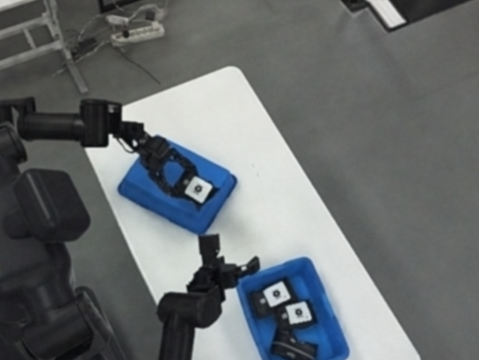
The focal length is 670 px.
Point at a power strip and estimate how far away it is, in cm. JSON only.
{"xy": [122, 40], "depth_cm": 326.6}
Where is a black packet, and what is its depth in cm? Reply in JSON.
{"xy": [199, 188], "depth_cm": 187.9}
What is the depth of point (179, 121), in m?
2.24
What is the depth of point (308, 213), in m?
2.13
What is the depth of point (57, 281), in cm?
133.4
